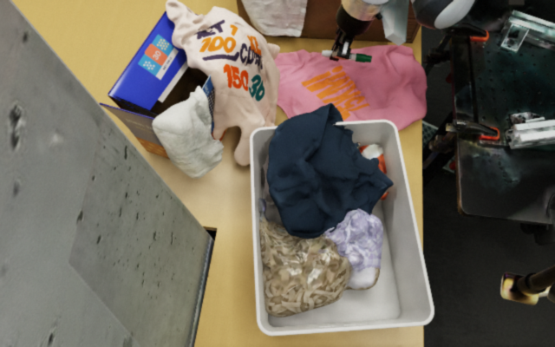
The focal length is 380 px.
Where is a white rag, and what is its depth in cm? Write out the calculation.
Position in the image: (172, 130)
Edge pixels: (167, 153), (211, 123)
Size in the image = sqrt((211 - 167)^2 + (153 - 123)^2) = 53 px
Actual size: about 10.3 cm
Distance from the camera = focal length * actual size / size in the image = 380 * 10.3 / 53 = 73.8 cm
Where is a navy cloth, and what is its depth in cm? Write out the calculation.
Position in the image: (306, 144)
Edge pixels: (298, 114), (344, 217)
Size in the image = sqrt((344 - 298)^2 + (217 - 114)^2) = 113 px
Actual size: about 21.8 cm
Distance from the camera = focal length * actual size / size in the image = 380 * 21.8 / 113 = 73.3 cm
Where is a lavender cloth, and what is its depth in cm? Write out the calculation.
Position in the image: (366, 232)
Edge pixels: (345, 256), (382, 225)
Size in the image = sqrt((382 - 345)^2 + (256 - 225)^2) = 48 px
Actual size: about 9.2 cm
Distance from the camera = focal length * actual size / size in the image = 380 * 9.2 / 48 = 72.8 cm
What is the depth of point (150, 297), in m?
0.540
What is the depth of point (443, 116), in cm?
179.7
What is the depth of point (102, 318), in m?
0.408
